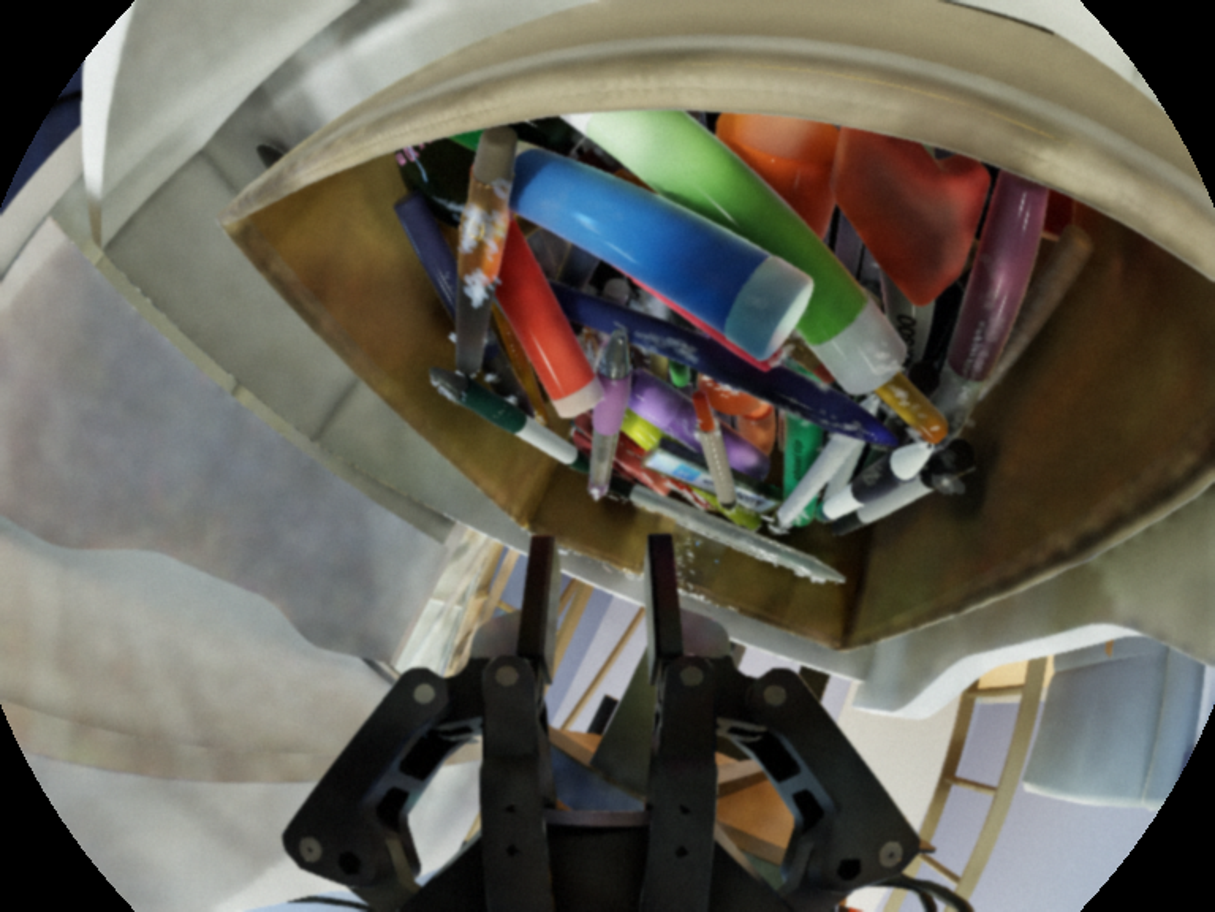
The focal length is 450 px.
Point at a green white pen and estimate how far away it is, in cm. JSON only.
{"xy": [462, 387], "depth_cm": 16.3}
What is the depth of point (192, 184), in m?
0.205
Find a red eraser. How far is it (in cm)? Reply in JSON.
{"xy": [915, 190], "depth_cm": 5.2}
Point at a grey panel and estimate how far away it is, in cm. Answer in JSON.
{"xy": [113, 415], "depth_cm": 10.0}
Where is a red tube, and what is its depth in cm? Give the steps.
Pixel: (532, 312)
Opposite edges: (511, 270), (585, 411)
Apparent span = sqrt((585 - 511)^2 + (411 - 270)^2) = 159 px
Actual span: about 4.7 cm
Distance from the camera = focal length * actual span / apparent span = 450 * 4.7 / 159 = 13.3 cm
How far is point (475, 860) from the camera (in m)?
0.061
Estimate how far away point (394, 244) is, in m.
0.133
